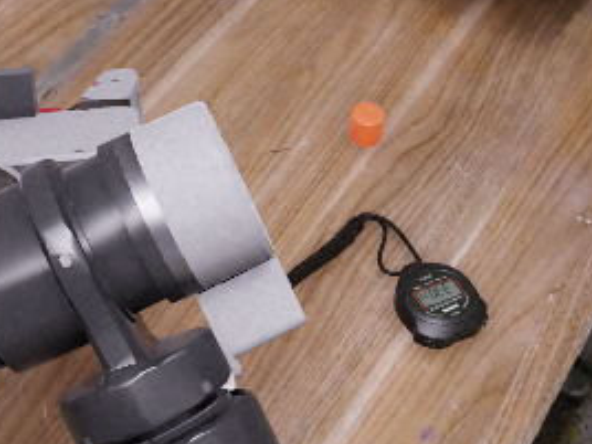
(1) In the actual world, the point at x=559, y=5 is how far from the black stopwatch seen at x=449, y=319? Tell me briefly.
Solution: Around 398mm, point to point.
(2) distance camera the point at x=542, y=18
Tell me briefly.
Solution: It's roughly 1175mm from the lens.
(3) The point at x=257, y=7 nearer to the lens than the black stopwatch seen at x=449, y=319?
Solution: no
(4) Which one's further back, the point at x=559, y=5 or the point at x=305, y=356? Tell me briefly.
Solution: The point at x=559, y=5 is the more distant one.
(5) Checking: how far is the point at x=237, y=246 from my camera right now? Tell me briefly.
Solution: The camera is 435mm from the point at x=237, y=246.
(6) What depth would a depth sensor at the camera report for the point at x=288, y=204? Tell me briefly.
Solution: The camera is 1012mm from the point at x=288, y=204.
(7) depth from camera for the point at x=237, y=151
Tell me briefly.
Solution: It's roughly 1045mm from the lens.
